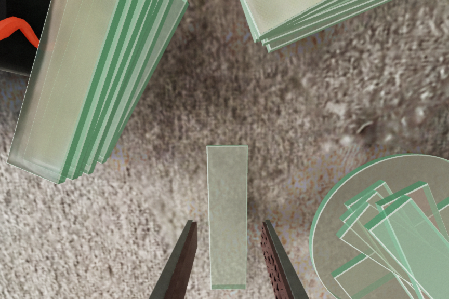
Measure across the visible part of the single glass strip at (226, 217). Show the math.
Actual size ≈ 2.9 cm
Endpoints: (208, 217), (246, 217)
Size in the image = 246 − 208 = 38 px
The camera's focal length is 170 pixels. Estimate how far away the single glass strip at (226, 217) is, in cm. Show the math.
Depth = focal length × actual size ÷ size in the image = 170 × 2.9 ÷ 38 = 13.0 cm
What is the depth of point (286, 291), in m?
0.068
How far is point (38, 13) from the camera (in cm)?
9.2
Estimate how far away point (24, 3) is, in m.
0.085
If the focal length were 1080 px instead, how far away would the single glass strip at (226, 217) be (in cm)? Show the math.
Depth = focal length × actual size ÷ size in the image = 1080 × 2.9 ÷ 38 = 82.4 cm
